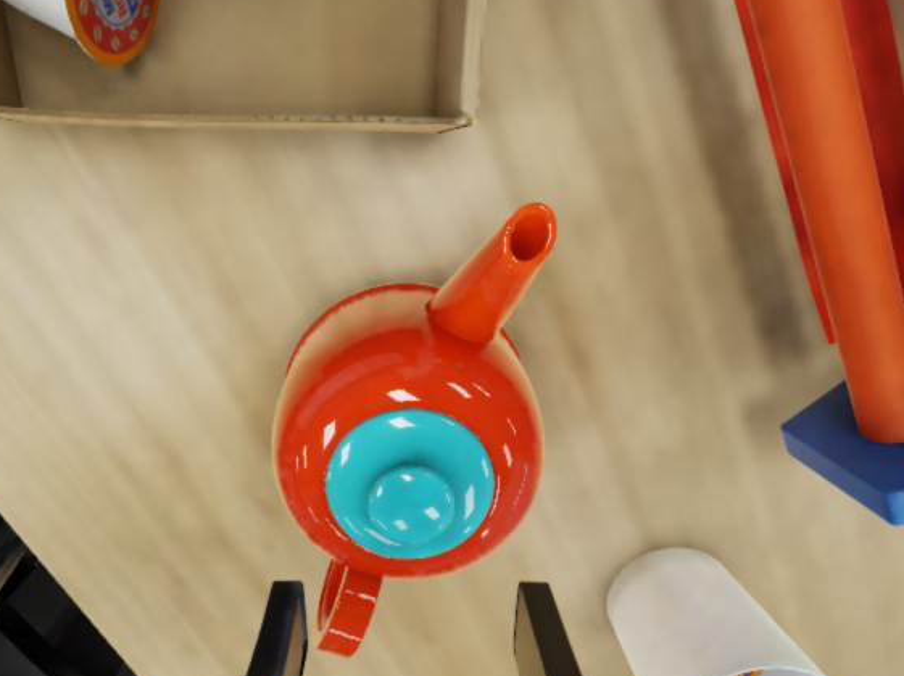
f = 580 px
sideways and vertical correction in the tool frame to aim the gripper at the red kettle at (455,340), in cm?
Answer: right 1.7, up 4.9
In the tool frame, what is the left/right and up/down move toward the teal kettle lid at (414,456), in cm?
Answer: right 0.3, up 1.6
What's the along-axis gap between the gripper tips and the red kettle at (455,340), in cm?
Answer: 6.9
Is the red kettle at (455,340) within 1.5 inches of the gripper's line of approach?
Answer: no
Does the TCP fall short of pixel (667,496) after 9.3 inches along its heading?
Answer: no
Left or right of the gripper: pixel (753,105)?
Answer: right
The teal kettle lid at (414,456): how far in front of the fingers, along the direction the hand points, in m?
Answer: 0.050
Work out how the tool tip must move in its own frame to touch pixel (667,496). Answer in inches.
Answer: right 5.4, down 2.1, forward 5.5
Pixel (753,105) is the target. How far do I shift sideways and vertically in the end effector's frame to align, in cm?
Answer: right 13.9, up 12.5
